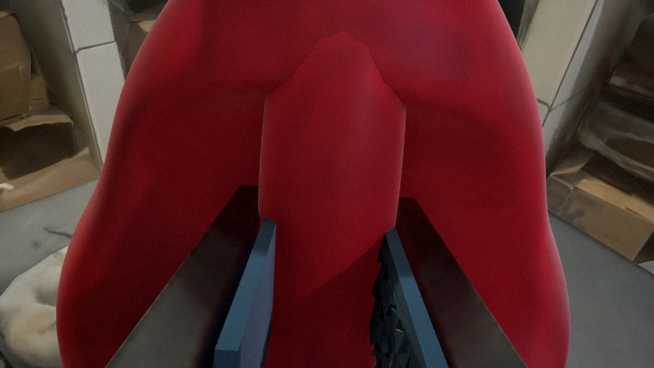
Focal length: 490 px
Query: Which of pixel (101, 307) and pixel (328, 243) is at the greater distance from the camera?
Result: pixel (101, 307)
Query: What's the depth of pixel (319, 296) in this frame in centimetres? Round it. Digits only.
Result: 7
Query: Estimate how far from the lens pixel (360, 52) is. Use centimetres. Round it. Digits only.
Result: 7
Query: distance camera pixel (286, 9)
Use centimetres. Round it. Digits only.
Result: 7
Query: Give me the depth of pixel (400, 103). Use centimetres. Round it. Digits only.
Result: 7
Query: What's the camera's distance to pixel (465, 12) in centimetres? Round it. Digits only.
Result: 8
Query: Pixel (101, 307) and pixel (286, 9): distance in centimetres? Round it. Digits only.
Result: 8
